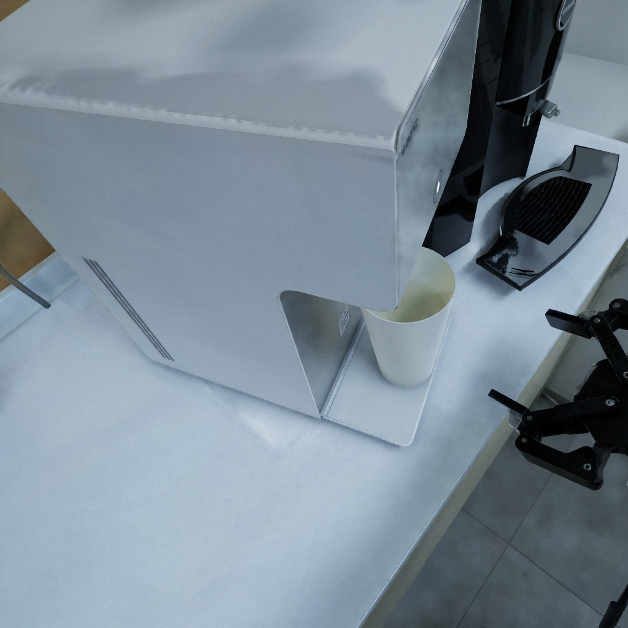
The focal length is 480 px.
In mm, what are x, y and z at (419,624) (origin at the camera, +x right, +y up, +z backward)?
(247, -728, -1125)

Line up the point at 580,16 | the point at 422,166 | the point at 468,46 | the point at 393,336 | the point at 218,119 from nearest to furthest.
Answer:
the point at 218,119 < the point at 422,166 < the point at 468,46 < the point at 393,336 < the point at 580,16

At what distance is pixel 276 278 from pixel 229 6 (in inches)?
6.67

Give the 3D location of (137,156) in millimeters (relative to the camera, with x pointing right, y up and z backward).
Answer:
(-102, 91, -276)

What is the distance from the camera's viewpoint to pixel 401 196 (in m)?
0.23

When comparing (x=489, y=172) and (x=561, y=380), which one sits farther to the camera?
(x=561, y=380)

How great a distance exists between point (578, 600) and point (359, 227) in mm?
1257

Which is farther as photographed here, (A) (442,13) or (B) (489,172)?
(B) (489,172)

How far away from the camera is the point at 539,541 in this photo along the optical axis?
1185 mm

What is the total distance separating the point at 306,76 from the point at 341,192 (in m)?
0.06

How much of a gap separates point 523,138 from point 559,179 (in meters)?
0.07

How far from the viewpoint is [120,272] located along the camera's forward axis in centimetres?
42.0

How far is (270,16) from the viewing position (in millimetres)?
277

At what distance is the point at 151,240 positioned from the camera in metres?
0.35

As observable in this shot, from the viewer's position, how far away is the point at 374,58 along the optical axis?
0.764 ft

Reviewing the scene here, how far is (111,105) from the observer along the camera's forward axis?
9.97 inches

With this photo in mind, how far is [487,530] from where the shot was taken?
121.5cm
